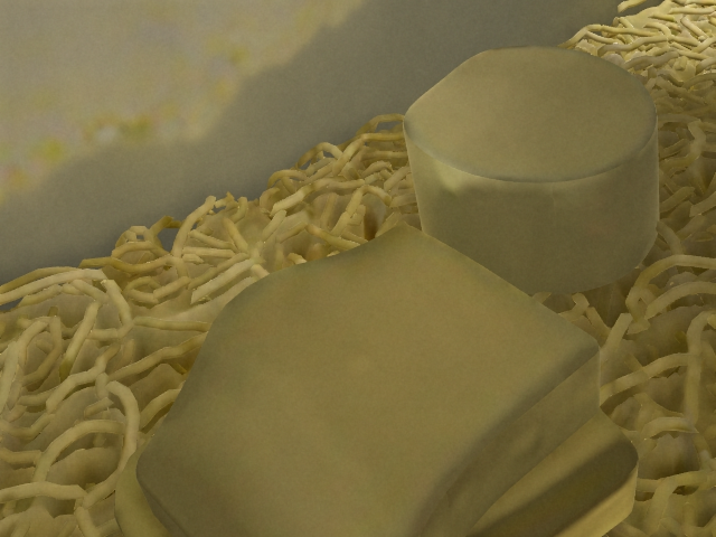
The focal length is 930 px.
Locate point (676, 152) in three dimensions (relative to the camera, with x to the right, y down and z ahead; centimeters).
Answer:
(10.9, -4.0, 31.9)

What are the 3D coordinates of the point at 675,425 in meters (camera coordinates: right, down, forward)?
(0.075, 0.037, 0.220)

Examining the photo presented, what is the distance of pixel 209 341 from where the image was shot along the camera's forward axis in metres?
0.202

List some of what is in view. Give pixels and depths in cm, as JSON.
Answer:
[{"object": "round yellow cheese block", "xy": [555, 130], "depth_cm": 25.5}]

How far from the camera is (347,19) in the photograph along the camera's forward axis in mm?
314

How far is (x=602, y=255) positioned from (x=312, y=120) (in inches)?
4.58

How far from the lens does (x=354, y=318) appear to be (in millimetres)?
203

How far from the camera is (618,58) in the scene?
1.222 ft

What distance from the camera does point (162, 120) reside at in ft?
0.942

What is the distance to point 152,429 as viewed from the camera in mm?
240

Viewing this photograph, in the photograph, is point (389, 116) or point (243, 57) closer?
point (243, 57)

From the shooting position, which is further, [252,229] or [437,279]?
[252,229]

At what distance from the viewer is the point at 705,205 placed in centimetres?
27.5

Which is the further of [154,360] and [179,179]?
[179,179]

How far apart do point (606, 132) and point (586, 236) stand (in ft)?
0.096

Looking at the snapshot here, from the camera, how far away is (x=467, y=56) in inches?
13.92

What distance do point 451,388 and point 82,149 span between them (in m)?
0.145

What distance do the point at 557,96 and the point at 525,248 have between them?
0.159 ft
